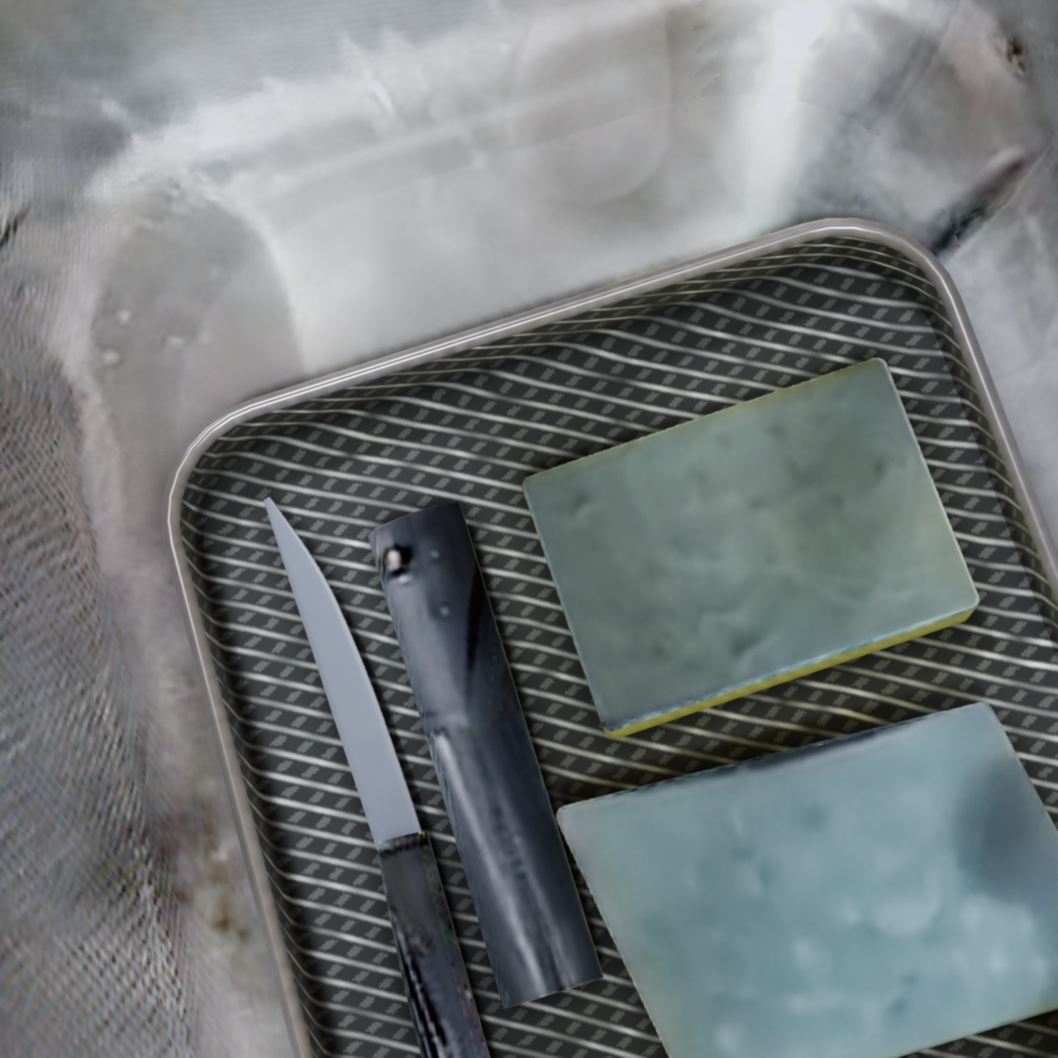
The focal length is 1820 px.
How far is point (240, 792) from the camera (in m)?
0.473
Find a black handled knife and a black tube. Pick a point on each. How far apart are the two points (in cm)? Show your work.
Black handled knife: at (454, 1003), depth ≈ 47.1 cm
Black tube: at (408, 557), depth ≈ 49.6 cm
Gap in the image plane ≈ 11.6 cm
Depth gap = 49.6 - 47.1 = 2.5 cm
Total distance = sqrt(gap in the image plane^2 + depth gap^2) = sqrt(11.6^2 + 2.5^2) = 11.9 cm
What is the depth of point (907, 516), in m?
0.480
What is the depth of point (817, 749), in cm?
46.6
